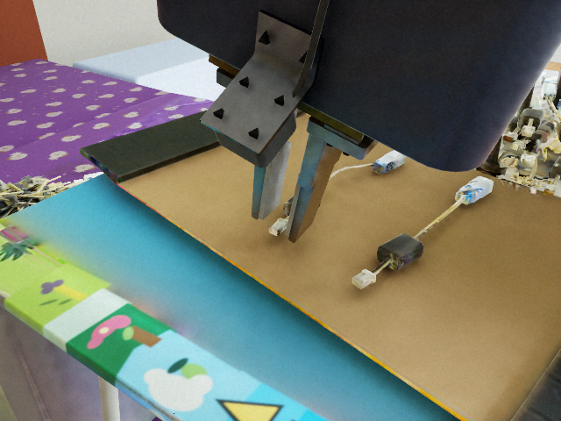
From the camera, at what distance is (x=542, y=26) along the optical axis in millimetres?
131

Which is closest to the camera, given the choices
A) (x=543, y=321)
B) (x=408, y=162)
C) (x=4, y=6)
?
(x=543, y=321)

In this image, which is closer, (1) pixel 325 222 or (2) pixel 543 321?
(2) pixel 543 321

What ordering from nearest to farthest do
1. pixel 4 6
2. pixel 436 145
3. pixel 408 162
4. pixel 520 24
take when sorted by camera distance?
pixel 520 24 → pixel 436 145 → pixel 408 162 → pixel 4 6

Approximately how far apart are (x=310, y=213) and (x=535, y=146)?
7.62 inches

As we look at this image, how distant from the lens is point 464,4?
0.134 metres

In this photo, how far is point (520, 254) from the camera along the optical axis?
10.62 inches

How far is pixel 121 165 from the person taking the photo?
364 mm

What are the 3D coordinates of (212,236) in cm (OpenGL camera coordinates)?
(-4.1, -1.6, -28.9)

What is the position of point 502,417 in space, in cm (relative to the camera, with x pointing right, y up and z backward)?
(8.4, -7.8, -18.2)

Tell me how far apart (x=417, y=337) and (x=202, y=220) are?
5.92 inches

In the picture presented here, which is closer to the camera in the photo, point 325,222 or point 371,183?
point 325,222

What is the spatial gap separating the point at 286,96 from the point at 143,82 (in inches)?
68.68

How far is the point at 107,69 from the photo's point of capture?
1870 mm

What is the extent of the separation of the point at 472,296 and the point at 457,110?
0.120 metres

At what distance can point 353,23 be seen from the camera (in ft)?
0.515

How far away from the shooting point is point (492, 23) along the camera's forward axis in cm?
13.3

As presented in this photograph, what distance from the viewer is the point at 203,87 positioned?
2043 mm

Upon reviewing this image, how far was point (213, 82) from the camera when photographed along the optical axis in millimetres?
2082

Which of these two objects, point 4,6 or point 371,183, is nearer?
point 371,183

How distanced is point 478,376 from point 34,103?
1.558m

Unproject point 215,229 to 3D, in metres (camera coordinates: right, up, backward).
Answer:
(-0.040, -0.012, -0.296)

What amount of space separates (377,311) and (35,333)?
30.4 centimetres
